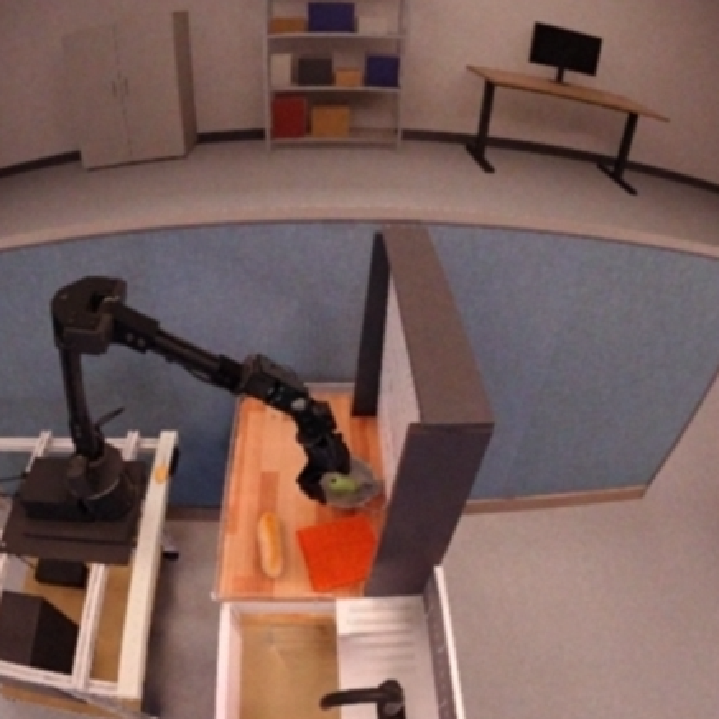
Of the spot at pixel (176,377) and the spot at pixel (619,476), the one sitting further away is the spot at pixel (619,476).
From the viewpoint of this photo, the toy bread roll near (270,522) is 66.8 centimeters away.
Of the two, the spot at pixel (252,469) and the orange cloth near (328,560), the one nearest the camera is the orange cloth near (328,560).
Looking through the camera, the spot at pixel (683,705) is about 81.7 centimeters away.
